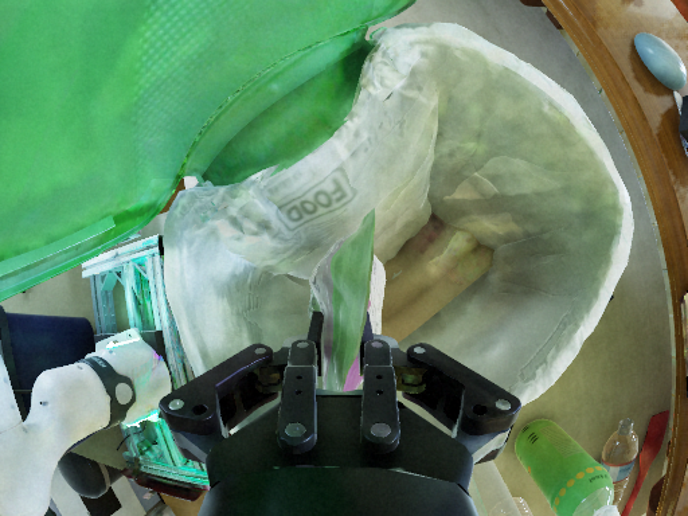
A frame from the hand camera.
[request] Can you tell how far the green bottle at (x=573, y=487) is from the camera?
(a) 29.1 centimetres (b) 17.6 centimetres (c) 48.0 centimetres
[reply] (b) 17.6 centimetres
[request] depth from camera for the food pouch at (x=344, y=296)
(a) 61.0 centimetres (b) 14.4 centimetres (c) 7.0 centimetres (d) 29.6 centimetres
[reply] (b) 14.4 centimetres
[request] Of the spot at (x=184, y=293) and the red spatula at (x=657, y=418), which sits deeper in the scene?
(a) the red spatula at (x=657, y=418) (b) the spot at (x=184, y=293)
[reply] (a) the red spatula at (x=657, y=418)
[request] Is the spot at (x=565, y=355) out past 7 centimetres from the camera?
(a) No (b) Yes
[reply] (b) Yes
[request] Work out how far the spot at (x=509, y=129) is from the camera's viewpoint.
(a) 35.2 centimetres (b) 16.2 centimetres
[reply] (b) 16.2 centimetres
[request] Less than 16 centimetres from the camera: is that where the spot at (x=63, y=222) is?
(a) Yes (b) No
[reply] (a) Yes
